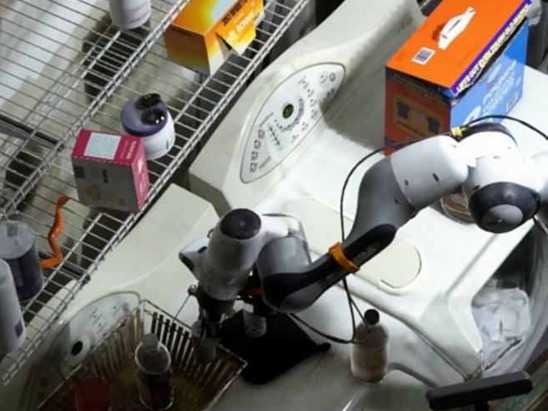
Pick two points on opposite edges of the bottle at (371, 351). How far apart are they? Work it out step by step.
Actual size ≈ 7.0 cm
Edges: (351, 351), (388, 352)
Size in pixels = sqrt((388 - 351)^2 + (352 - 351)^2) = 37 px
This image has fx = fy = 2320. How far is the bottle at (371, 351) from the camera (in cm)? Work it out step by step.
Depth = focal length * actual size / size in pixels = 2320 * 7.0 / 37 = 438.9 cm
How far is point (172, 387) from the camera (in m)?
4.389
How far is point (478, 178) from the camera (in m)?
3.940
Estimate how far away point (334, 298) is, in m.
4.545
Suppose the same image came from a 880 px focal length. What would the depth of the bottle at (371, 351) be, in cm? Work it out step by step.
Depth = focal length * actual size / size in pixels = 880 * 7.0 / 37 = 166.5 cm
